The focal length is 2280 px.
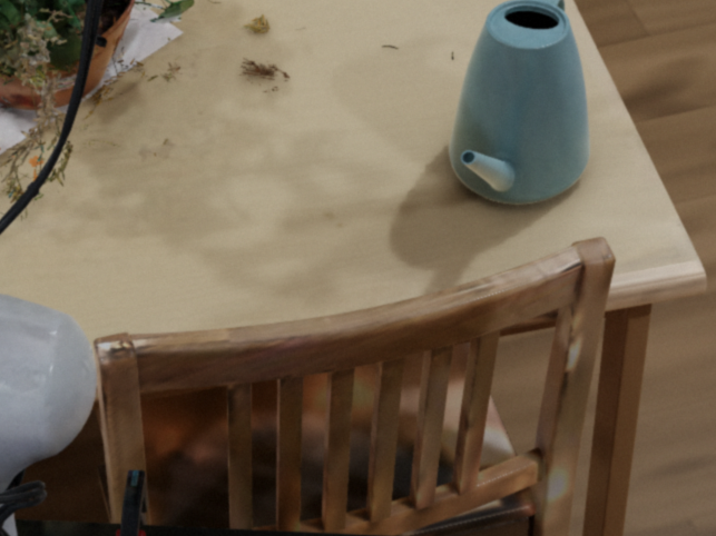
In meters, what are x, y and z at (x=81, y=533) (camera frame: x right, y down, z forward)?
(-0.231, 0.222, 1.897)

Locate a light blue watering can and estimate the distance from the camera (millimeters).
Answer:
(528, 91), 2128 millimeters

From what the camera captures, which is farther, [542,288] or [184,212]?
[184,212]

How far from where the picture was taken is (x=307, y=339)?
1942 millimetres

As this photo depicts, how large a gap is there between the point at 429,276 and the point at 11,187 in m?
0.426

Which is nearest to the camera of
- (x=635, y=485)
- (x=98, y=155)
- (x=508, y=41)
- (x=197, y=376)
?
(x=197, y=376)

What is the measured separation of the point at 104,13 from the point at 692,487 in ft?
3.523

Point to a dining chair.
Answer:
[410,460]

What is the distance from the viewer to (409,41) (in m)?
2.390

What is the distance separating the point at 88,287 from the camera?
2.139m

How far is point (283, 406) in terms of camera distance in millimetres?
2028

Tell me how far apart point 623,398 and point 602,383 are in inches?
2.03

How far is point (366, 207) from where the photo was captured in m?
2.213

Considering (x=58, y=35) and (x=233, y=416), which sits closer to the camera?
(x=233, y=416)

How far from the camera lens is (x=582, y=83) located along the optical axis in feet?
7.152

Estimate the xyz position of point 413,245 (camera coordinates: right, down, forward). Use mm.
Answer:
(53, -22, 2176)

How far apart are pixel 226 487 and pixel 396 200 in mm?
362

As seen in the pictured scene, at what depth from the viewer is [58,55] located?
2200 mm

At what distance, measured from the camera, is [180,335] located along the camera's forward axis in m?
1.947
